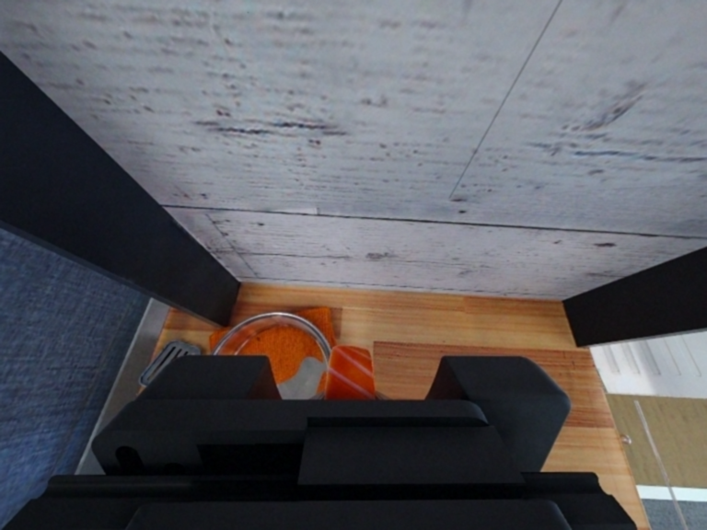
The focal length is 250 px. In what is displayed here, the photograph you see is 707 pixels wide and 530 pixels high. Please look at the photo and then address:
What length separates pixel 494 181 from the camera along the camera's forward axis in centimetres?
11.3

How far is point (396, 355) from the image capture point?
22.5cm

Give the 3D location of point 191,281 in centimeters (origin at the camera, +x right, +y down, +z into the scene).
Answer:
(-11.4, 1.1, 17.3)

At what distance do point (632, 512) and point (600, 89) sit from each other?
29.1 cm

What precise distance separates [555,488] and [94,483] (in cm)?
6.7

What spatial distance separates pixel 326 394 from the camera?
0.136 meters

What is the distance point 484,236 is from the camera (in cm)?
15.3

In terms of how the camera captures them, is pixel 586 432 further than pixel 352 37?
Yes

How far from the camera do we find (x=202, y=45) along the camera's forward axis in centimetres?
7.2

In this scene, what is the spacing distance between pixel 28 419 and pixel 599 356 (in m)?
0.478

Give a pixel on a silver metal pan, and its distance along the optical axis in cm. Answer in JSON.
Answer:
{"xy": [304, 375], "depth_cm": 20.8}

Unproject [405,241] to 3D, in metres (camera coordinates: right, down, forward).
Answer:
(0.034, -0.016, 0.164)

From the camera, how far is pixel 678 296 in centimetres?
16.2

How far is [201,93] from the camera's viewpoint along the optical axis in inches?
3.30

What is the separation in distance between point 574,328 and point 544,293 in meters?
0.044

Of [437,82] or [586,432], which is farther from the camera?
[586,432]

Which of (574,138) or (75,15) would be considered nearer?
(75,15)

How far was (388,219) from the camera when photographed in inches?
5.62
